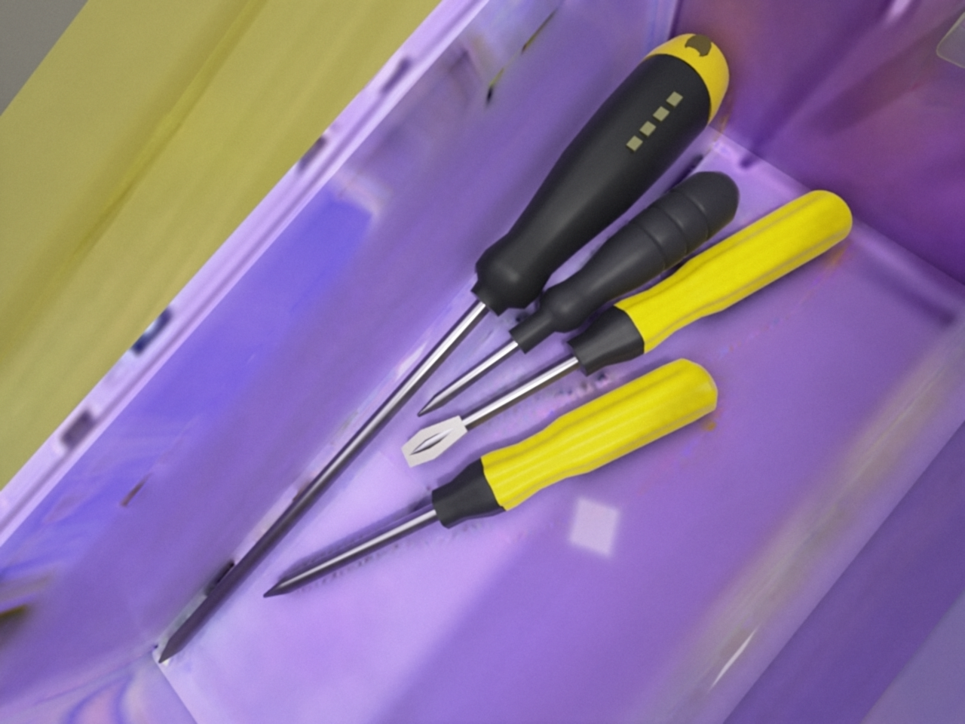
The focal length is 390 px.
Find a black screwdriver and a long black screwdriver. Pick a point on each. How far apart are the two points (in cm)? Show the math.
Black screwdriver: pixel (668, 228), depth ≈ 10.4 cm
Long black screwdriver: pixel (574, 211), depth ≈ 10.5 cm
Gap across the image ≈ 2.6 cm
Depth gap = 10.5 − 10.4 = 0.1 cm
Straight-line distance = √(gap across the image² + depth gap²) = √(2.6² + 0.1²) = 2.6 cm
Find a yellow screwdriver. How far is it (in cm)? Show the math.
Pixel: (543, 452)
Edge pixels: (265, 597), (711, 377)
Size in the image = √((711 − 265)² + (597 − 377)²) = 497 px
True size ≈ 13.7 cm
Distance = focal length × true size / size in the image = 390 × 13.7 / 497 = 10.8 cm
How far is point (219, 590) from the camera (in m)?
0.117
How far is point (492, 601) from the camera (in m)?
0.113
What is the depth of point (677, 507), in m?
0.110
